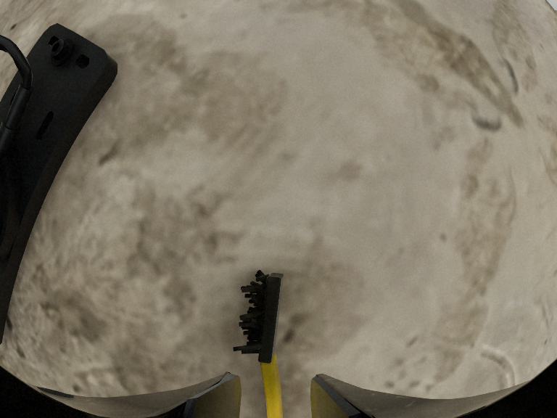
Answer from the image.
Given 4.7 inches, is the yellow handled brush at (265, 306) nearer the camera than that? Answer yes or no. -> Yes
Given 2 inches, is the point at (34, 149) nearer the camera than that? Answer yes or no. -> No
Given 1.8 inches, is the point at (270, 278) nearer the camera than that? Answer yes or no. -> No
